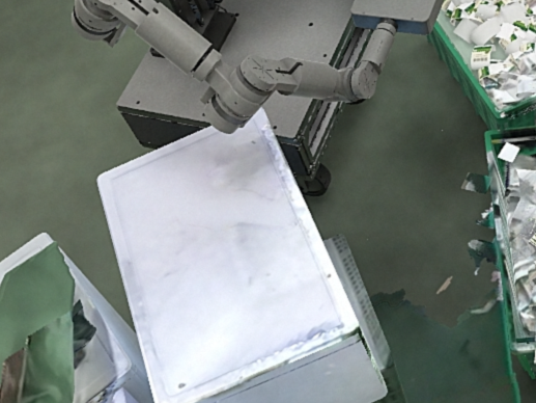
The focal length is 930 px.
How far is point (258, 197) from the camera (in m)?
1.855
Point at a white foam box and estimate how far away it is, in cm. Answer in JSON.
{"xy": [217, 216], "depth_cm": 185.2}
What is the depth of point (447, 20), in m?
2.607
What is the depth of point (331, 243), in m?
2.116
